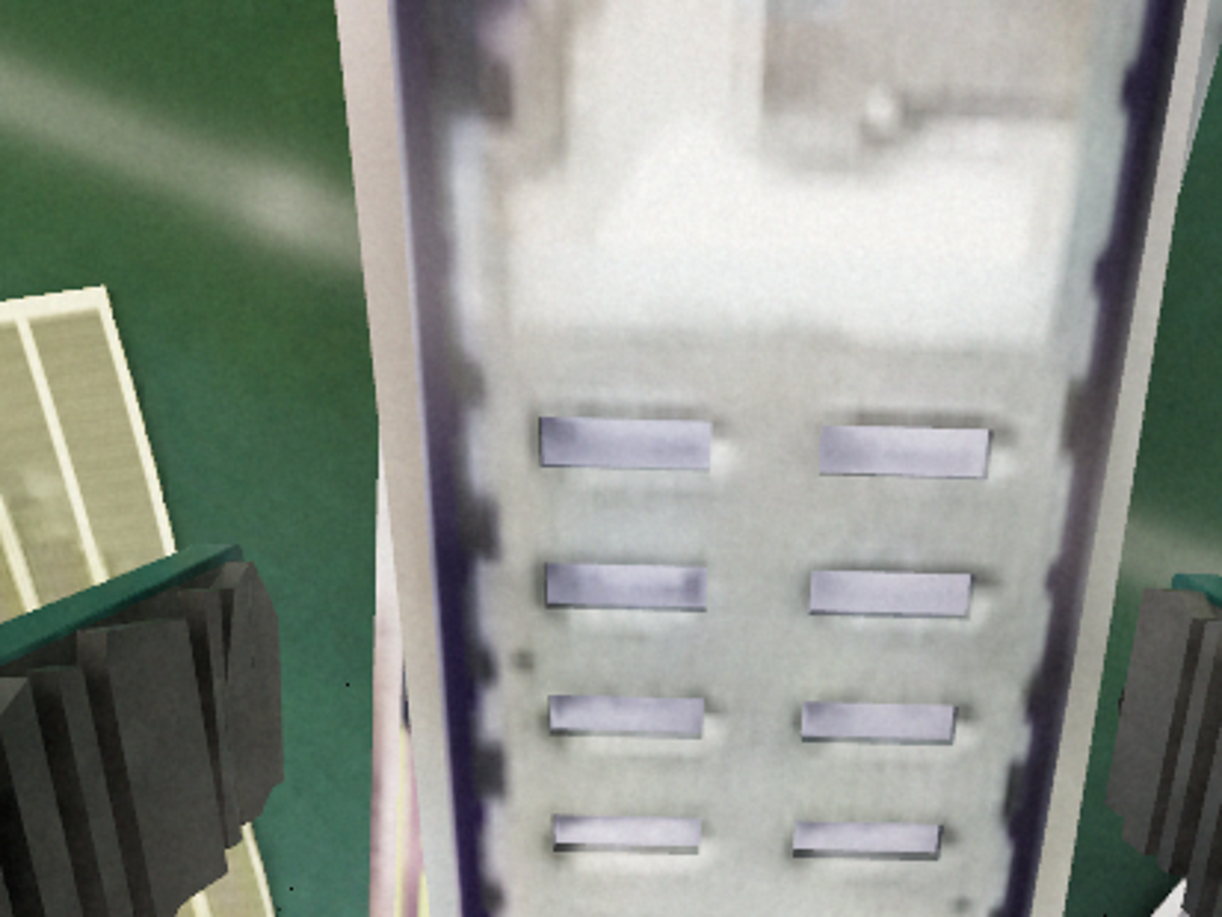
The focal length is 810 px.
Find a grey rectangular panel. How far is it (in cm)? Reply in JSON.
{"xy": [750, 495], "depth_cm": 9.1}
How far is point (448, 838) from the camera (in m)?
0.109
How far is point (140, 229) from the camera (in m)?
0.210
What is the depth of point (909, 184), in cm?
8.2
